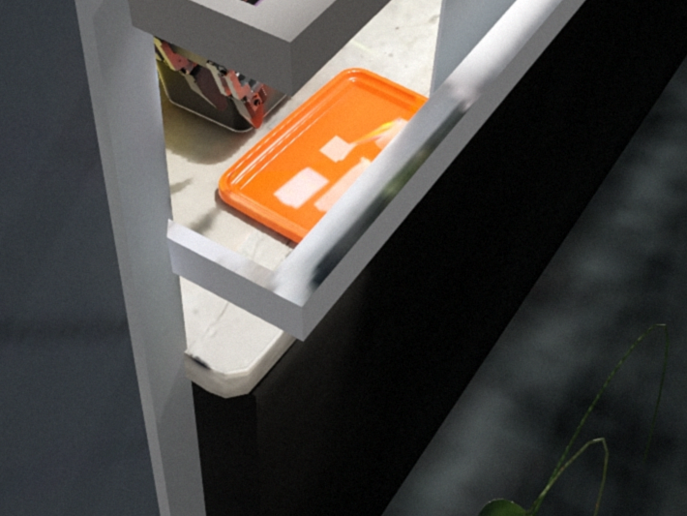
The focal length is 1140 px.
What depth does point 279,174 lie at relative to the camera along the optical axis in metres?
0.923

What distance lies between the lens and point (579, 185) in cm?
159.1

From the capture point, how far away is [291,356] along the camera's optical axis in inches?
33.23

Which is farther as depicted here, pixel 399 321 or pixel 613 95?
pixel 613 95

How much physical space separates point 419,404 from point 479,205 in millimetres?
261

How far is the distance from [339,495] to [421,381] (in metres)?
0.174

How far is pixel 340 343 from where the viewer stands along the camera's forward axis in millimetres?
934

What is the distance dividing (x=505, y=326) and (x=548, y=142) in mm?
331

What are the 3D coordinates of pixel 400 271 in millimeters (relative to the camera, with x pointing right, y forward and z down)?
(50, 1000, 12)

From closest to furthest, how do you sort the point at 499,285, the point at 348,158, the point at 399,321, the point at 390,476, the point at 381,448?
1. the point at 348,158
2. the point at 399,321
3. the point at 381,448
4. the point at 390,476
5. the point at 499,285

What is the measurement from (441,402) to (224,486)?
498mm

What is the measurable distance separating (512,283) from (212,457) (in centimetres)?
64.9

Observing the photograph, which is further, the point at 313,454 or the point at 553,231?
the point at 553,231

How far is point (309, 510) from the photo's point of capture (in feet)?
3.489

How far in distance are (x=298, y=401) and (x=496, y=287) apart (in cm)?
54.2

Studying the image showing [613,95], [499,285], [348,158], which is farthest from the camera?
[613,95]

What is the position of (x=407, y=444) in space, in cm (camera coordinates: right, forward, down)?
(7.5, 132.0, 21.7)

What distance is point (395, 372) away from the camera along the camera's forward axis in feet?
3.709

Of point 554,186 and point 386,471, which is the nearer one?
point 386,471

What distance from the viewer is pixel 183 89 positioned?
95.1 centimetres

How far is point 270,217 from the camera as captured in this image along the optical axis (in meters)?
0.878

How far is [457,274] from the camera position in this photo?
1.187 meters

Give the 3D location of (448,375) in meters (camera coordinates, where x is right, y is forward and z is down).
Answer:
(0.125, 1.356, 0.139)
